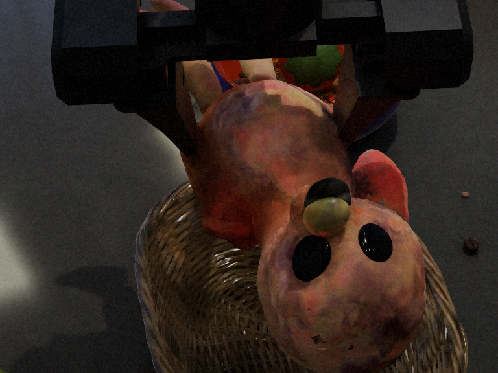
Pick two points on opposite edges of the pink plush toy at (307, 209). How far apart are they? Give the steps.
Actual span ≈ 15.7 cm
Endpoints: (230, 89), (401, 355)
Span in the image = √((401 − 230)² + (355 − 89)²) = 316 px
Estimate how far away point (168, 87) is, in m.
0.588
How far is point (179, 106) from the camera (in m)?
0.592
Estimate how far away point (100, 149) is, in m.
0.858
